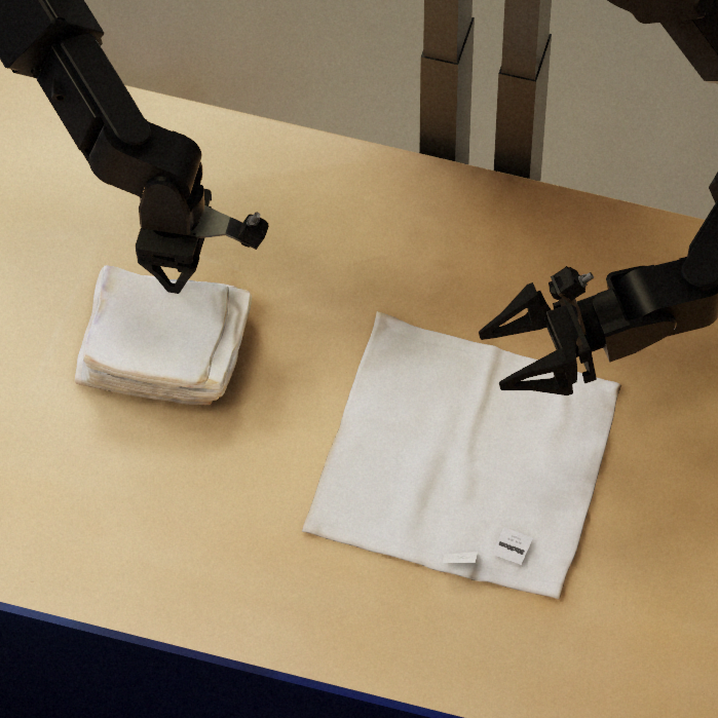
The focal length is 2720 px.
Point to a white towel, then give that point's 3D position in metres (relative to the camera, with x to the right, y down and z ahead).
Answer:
(531,468), at (0.194, 0.124, 3.054)

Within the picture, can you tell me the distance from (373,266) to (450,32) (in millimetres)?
291

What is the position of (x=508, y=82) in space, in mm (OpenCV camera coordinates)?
(175, -323, 3182)

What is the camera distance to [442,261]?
126.70 inches

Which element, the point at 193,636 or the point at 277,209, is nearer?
the point at 193,636

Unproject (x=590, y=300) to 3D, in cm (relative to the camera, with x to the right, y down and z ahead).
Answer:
(24.8, -6.3, 291.0)

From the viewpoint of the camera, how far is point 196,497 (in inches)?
119.68

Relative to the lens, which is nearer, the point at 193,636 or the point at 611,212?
the point at 193,636

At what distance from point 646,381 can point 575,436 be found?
0.113 m

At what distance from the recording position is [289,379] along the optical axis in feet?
10.259

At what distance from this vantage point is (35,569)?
2991 mm

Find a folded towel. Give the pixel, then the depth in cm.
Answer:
(166, 342), 306.3 cm

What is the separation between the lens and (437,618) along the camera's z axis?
116.17 inches

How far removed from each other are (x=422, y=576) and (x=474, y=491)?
0.123m

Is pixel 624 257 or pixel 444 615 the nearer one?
pixel 444 615

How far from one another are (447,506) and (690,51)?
1.867ft

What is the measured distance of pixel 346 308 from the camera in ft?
10.438

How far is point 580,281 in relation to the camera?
9.319 ft

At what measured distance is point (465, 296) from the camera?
3.190 meters
